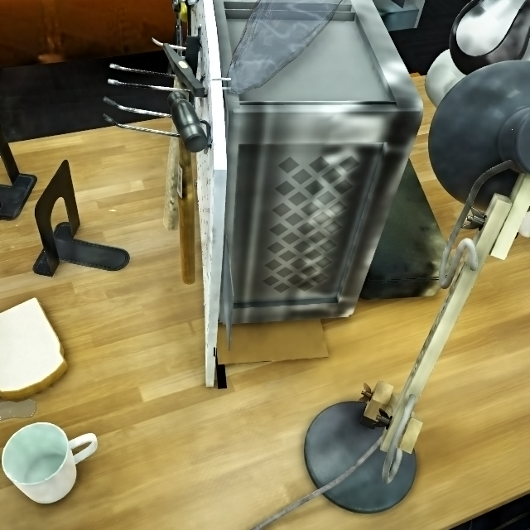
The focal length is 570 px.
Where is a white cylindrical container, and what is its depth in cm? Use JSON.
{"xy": [35, 472], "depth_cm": 71.2}
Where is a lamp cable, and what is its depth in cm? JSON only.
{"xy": [282, 513], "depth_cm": 68.9}
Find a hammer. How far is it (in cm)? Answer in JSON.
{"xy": [190, 141], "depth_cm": 58.3}
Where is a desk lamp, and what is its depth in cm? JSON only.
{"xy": [481, 178], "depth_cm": 48.4}
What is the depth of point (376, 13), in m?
0.73
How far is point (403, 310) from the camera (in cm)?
92.6
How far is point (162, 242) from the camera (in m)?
0.98
